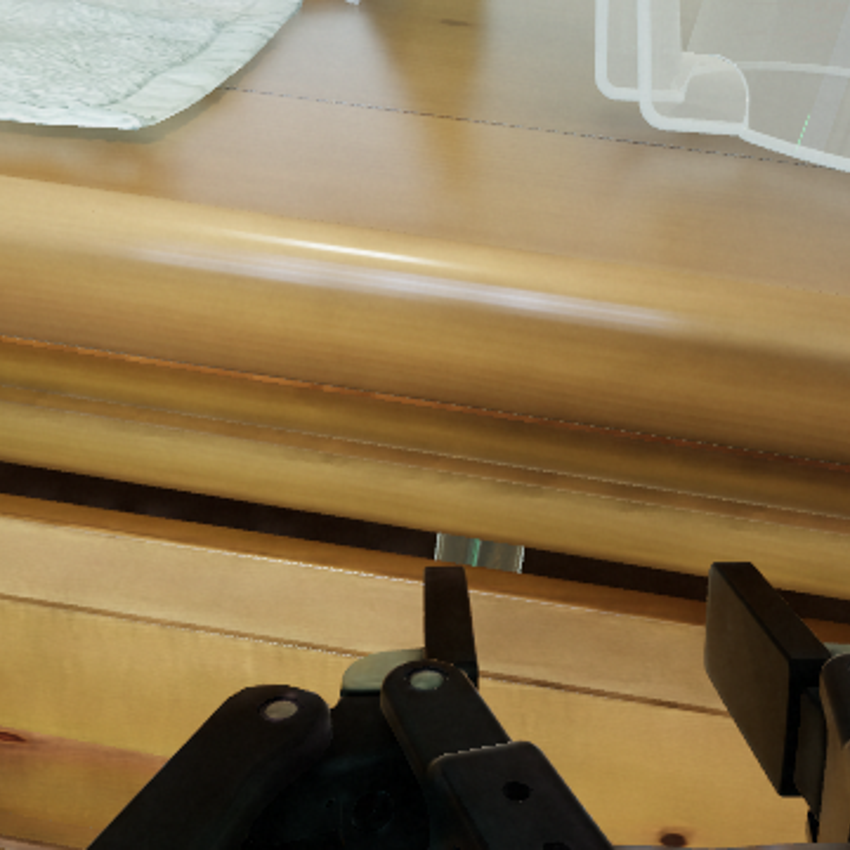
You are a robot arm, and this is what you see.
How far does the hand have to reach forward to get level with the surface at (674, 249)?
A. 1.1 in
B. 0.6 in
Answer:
A
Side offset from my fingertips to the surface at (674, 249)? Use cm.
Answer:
1.9 cm right
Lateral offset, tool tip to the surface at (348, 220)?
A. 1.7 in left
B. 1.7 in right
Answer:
A
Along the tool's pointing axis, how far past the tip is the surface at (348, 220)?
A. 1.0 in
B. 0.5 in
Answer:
A
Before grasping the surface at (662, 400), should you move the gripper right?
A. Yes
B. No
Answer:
A
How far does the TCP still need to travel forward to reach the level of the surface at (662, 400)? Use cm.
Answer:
1.8 cm
